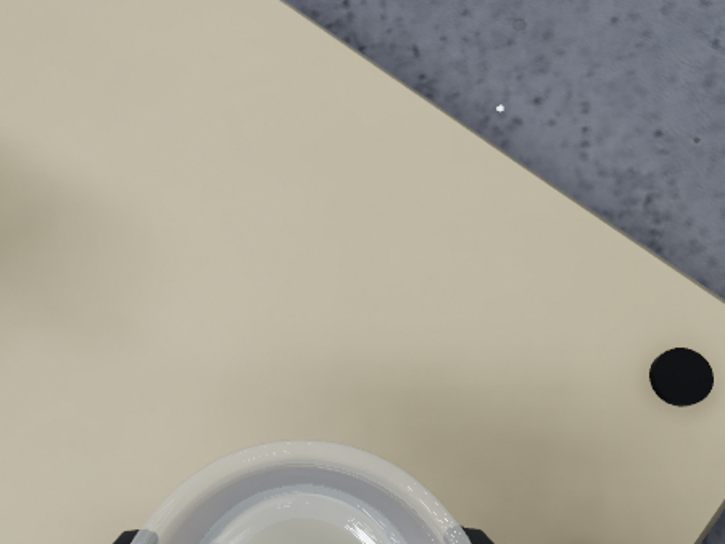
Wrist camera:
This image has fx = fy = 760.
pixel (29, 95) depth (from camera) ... 20 cm.
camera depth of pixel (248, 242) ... 19 cm.
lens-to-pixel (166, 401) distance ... 18 cm.
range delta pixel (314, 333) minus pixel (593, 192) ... -4 cm.
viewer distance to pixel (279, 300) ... 19 cm.
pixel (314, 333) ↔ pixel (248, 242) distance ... 3 cm.
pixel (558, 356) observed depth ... 19 cm.
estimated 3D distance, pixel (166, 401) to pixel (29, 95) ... 9 cm.
